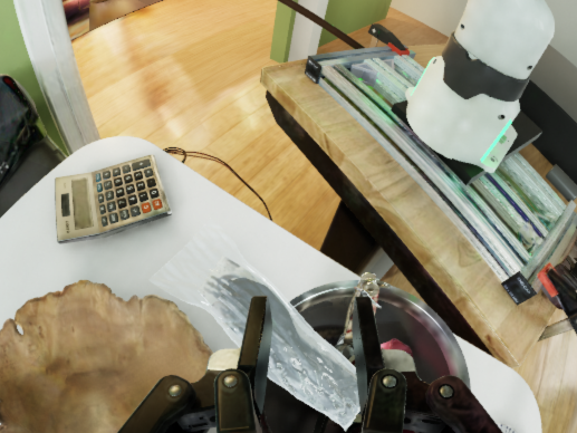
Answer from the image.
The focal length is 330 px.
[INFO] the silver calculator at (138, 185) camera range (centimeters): 38
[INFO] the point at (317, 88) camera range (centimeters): 53
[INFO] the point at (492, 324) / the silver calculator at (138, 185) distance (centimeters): 47
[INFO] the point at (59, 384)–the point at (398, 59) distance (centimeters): 73
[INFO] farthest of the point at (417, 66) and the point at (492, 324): point at (417, 66)
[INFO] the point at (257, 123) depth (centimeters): 159
